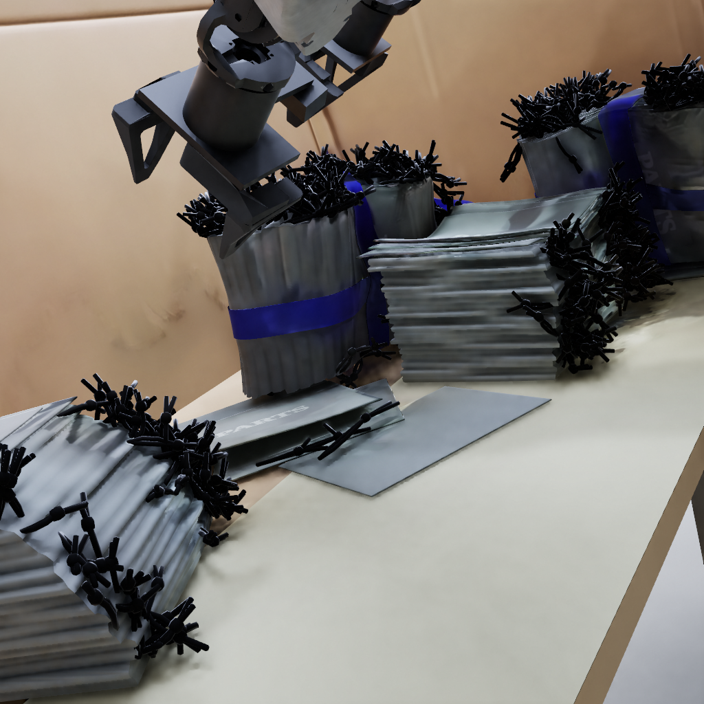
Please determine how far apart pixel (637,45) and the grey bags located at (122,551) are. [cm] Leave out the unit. 90.0
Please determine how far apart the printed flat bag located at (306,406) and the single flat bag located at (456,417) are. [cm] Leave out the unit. 16.7
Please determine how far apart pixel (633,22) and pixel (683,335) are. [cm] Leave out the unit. 48.0
